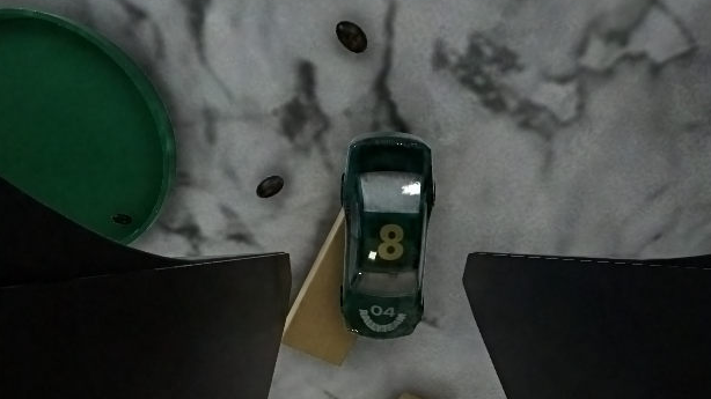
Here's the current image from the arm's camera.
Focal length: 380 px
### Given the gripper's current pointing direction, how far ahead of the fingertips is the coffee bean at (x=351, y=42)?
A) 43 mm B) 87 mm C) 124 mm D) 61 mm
A)

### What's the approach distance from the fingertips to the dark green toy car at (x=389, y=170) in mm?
11 mm.

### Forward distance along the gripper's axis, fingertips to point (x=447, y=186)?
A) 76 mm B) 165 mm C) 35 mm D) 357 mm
C)

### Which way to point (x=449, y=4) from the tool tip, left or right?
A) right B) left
A)

